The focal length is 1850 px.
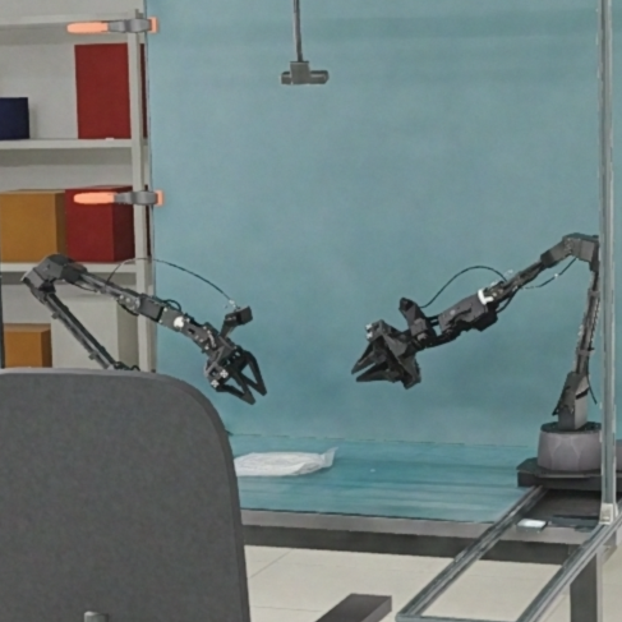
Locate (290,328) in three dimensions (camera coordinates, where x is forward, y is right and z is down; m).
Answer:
(4.158, -0.046, 0.040)

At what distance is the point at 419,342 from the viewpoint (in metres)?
3.621

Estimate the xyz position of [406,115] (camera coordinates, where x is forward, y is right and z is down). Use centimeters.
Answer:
(400.6, 20.8, -42.4)

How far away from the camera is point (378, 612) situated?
291.0 centimetres

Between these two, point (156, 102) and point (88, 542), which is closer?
point (88, 542)

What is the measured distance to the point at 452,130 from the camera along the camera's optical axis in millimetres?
3975

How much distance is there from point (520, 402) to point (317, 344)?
1.569 ft

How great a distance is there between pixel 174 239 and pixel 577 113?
0.976 metres

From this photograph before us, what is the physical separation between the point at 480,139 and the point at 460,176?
92 millimetres

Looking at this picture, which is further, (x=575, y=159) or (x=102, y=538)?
(x=575, y=159)

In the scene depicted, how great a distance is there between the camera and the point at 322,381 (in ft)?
13.599

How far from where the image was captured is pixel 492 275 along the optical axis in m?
3.982

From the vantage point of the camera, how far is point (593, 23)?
3844 mm

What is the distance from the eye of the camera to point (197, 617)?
2665mm

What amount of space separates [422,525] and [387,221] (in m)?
0.927

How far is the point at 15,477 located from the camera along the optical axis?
270.7cm

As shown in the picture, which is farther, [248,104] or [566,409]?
[248,104]
